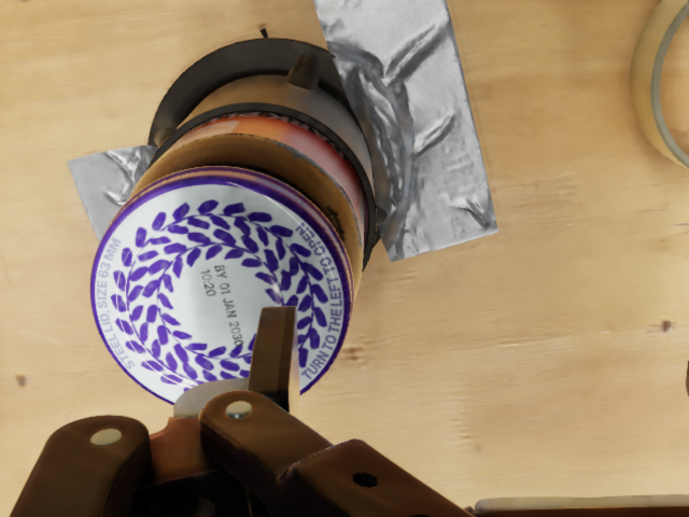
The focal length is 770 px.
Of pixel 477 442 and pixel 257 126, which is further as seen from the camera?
pixel 477 442

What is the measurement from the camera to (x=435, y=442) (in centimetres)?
36.2

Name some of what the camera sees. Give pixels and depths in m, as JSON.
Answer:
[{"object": "tape roll", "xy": [645, 114], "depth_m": 0.293}, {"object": "black holder", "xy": [313, 93], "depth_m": 0.281}]

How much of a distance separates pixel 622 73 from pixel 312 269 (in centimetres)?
17.9

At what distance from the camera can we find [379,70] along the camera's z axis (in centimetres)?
30.2

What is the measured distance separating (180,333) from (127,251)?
0.025m

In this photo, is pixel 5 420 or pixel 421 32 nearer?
pixel 421 32

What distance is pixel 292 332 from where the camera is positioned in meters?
0.143

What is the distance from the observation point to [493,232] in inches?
12.81

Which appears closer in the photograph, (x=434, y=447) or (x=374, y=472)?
(x=374, y=472)

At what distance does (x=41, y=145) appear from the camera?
0.317 m

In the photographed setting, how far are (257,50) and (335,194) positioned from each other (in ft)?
0.365

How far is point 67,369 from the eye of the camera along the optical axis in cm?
35.3

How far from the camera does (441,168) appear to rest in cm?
31.6

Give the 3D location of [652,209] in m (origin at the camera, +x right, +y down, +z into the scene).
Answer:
(0.128, -0.020, 0.321)

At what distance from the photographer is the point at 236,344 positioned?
7.74 inches

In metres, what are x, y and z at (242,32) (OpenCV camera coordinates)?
(-0.039, -0.087, 0.299)
